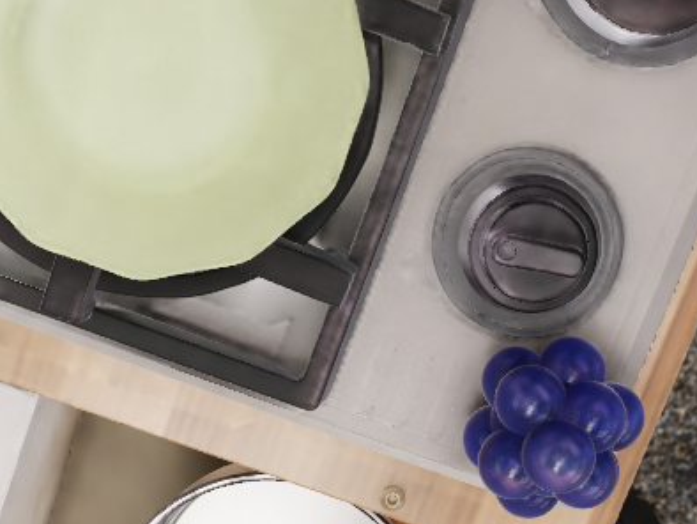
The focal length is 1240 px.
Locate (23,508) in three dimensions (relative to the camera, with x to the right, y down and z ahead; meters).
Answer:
(-0.100, 0.076, 0.389)

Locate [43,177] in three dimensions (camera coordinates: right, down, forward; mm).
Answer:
(-71, -19, 294)

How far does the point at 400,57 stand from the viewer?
1.024 feet

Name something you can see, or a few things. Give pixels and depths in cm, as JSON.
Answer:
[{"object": "blue fruit", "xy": [581, 423], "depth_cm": 29.6}, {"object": "light green plate", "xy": [99, 108], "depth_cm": 29.5}]

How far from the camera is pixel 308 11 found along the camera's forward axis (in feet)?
0.936

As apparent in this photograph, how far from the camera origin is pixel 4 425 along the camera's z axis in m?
0.345

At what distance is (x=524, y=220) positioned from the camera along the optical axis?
30.3 cm

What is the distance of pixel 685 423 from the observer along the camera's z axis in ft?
2.896

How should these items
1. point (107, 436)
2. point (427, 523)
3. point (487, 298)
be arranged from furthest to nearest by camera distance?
1. point (107, 436)
2. point (427, 523)
3. point (487, 298)

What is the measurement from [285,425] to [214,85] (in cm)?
10.0

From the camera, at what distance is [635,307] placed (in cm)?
32.0

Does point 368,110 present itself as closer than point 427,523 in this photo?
Yes

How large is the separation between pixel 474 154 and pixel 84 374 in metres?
0.121

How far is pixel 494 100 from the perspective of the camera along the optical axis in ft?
1.027

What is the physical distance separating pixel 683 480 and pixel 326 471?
610 millimetres

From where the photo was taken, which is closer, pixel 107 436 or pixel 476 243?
pixel 476 243

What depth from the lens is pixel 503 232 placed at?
0.990 ft

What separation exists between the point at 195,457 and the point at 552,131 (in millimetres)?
196
